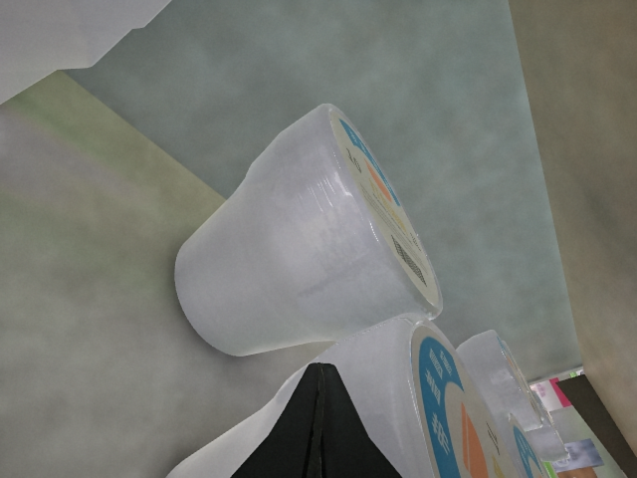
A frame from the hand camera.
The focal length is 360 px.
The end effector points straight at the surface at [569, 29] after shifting 13 centimetres to the right and 10 centimetres up.
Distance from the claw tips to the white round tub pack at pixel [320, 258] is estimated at 8 centimetres.
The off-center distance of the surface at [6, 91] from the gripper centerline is 14 centimetres to the left.
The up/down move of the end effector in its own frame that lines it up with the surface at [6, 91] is 7 centimetres up.
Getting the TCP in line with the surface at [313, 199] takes 0 centimetres to the left and 3 centimetres up.
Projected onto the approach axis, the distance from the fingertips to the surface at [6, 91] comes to 10 centimetres.
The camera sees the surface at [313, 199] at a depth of 16 centimetres.
